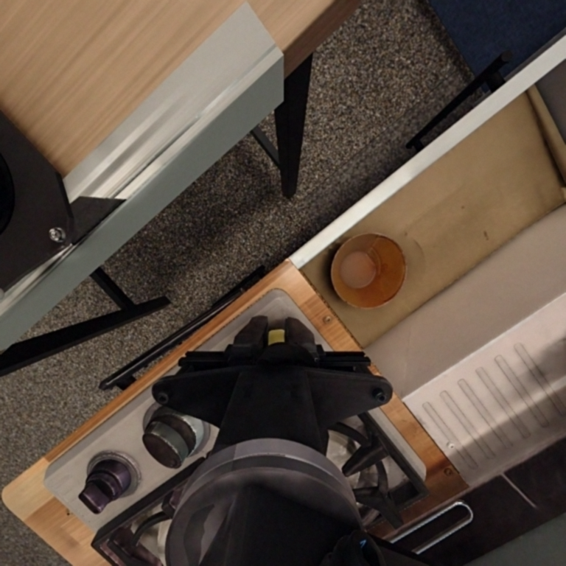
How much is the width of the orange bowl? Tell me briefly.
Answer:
The true width of the orange bowl is 86mm.
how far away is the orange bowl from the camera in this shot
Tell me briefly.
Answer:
In camera coordinates, the orange bowl has a depth of 238mm.
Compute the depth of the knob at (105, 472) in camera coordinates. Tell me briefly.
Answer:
The camera sees the knob at (105, 472) at a depth of 165mm.
